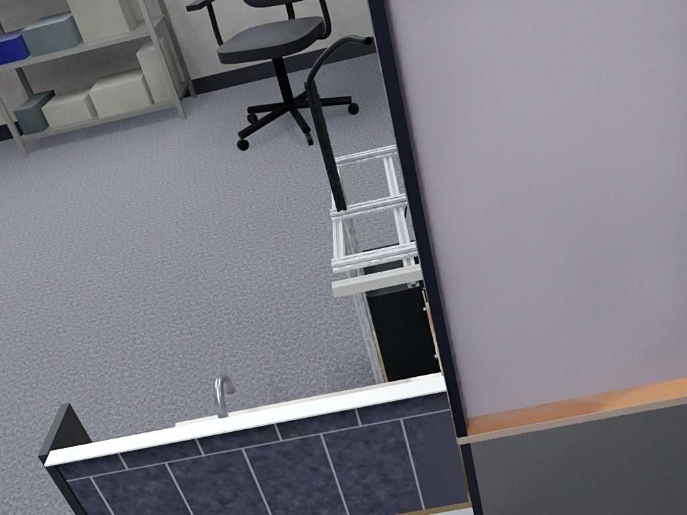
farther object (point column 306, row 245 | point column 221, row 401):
Point column 306, row 245
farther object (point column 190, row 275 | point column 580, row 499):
Point column 190, row 275
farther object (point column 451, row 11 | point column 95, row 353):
Point column 95, row 353
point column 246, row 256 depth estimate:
2.6 m
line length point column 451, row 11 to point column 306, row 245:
2.0 m
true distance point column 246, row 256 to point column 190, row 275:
0.2 m
